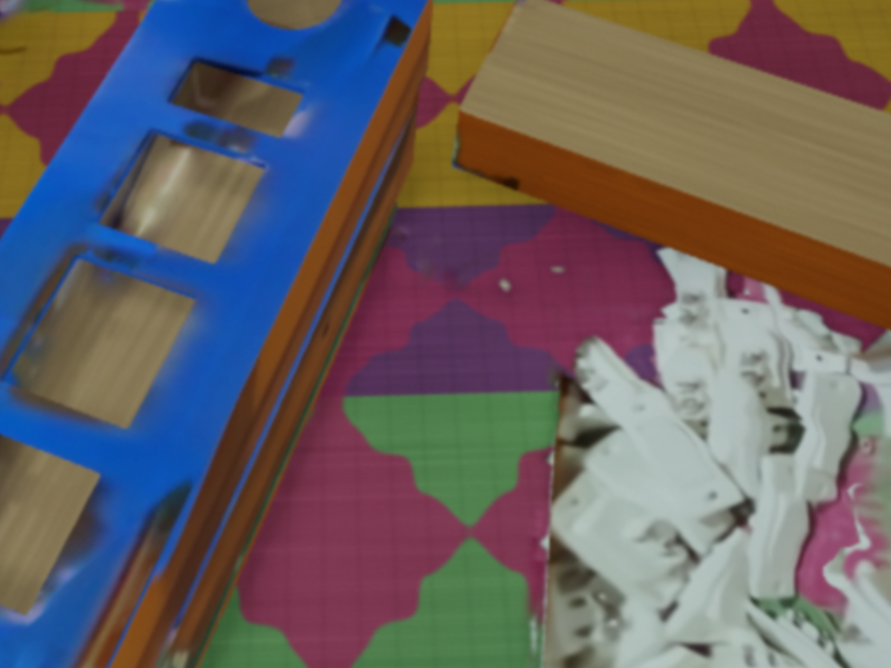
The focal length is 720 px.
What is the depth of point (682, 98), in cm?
31.9
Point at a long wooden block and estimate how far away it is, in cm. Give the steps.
Location: (836, 208)
Opposite edges: (719, 267), (782, 78)
Size in pixels = √((782 − 719)² + (267 − 78)²) = 199 px
Physical size ≈ 8.7 cm
Depth = focal length × physical size ÷ size in pixels = 720 × 8.7 ÷ 199 = 31.5 cm
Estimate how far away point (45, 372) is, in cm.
21.9
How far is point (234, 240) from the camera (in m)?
0.195
